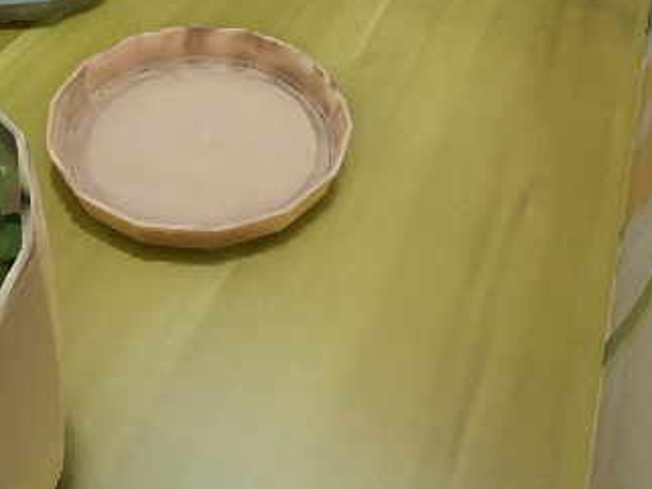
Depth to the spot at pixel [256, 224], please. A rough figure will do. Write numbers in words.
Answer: twenty-eight centimetres
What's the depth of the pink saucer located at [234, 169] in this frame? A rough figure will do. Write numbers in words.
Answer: thirty-one centimetres
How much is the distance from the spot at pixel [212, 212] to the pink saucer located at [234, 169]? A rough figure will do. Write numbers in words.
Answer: three centimetres
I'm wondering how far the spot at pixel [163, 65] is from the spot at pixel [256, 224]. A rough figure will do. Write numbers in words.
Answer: thirteen centimetres
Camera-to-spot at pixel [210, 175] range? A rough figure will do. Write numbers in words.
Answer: thirty-one centimetres
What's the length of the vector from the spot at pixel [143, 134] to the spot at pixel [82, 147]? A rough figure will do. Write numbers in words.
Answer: three centimetres
